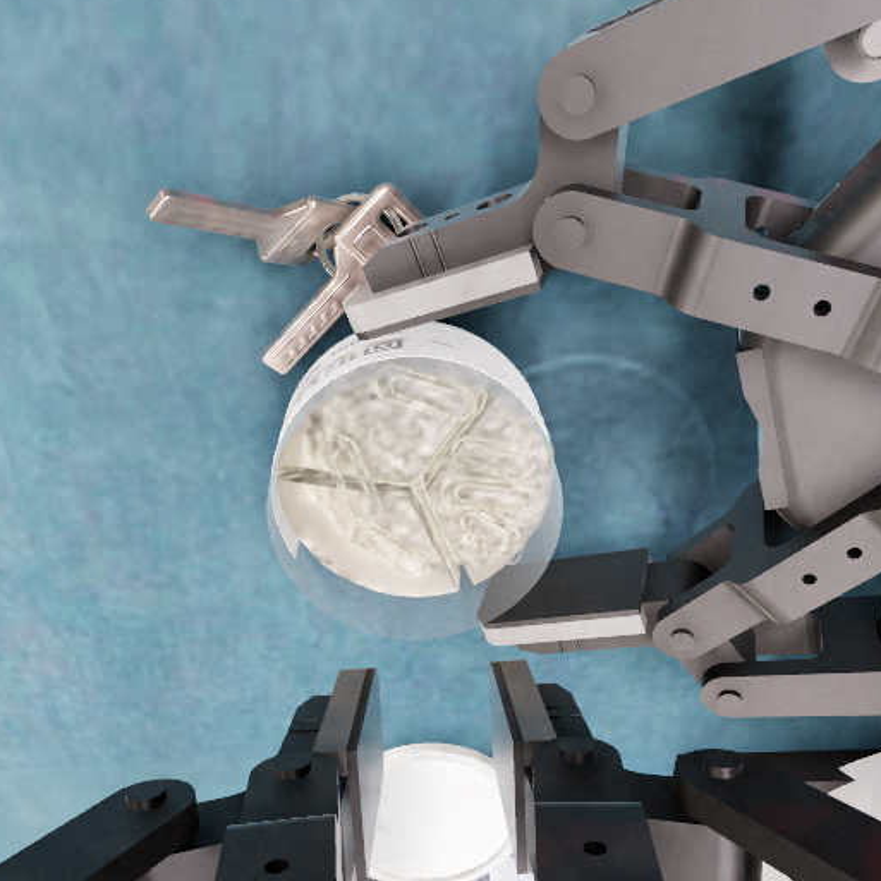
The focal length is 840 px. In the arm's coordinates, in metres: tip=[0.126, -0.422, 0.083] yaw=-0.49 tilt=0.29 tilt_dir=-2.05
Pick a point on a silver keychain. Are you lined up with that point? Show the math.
Silver keychain: pixel (309, 218)
Where the gripper would land: (430, 598)
Offset right in the image ≈ -0.018 m
Offset up in the image ≈ 0.081 m
Image right, in the arm's axes = (cos(yaw), sin(yaw)) = (cos(-0.49), sin(-0.49)) = (0.882, -0.471)
Image up, in the arm's axes = (-sin(yaw), cos(yaw)) = (0.471, 0.882)
Move = offset right × image right + offset up × image up = -0.018 × (0.882, -0.471) + 0.081 × (0.471, 0.882) = (0.022, 0.080) m
Target = tip + move = (0.126, -0.422) + (0.022, 0.080) = (0.148, -0.342) m
Distance to move = √(0.022² + 0.080²) = 0.083 m
Lined up (within 0.02 m)? 0.083 ≥ 0.02, so no
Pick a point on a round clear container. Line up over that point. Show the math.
Round clear container: pixel (383, 617)
Where the gripper would land: (430, 598)
Offset right in the image ≈ -0.010 m
Offset up in the image ≈ 0.002 m
Image right, in the arm's axes = (cos(yaw), sin(yaw)) = (cos(-0.49), sin(-0.49)) = (0.882, -0.471)
Image up, in the arm's axes = (-sin(yaw), cos(yaw)) = (0.471, 0.882)
Move = offset right × image right + offset up × image up = -0.010 × (0.882, -0.471) + 0.002 × (0.471, 0.882) = (-0.008, 0.006) m
Target = tip + move = (0.126, -0.422) + (-0.008, 0.006) = (0.118, -0.416) m
Distance to move = √((-0.008)² + 0.006²) = 0.010 m
Already lined up (within 0.02 m)? 0.010 < 0.02, so yes
